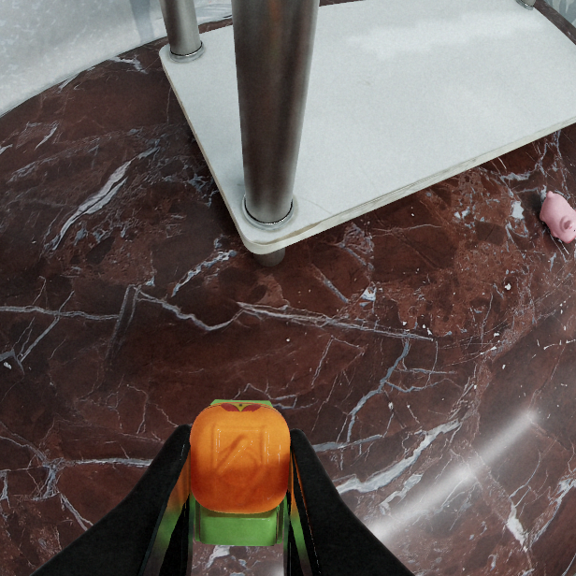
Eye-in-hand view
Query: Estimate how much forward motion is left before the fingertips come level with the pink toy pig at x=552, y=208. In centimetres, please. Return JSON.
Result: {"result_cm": 17.8}
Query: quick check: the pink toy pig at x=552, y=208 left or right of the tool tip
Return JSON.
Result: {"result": "right"}
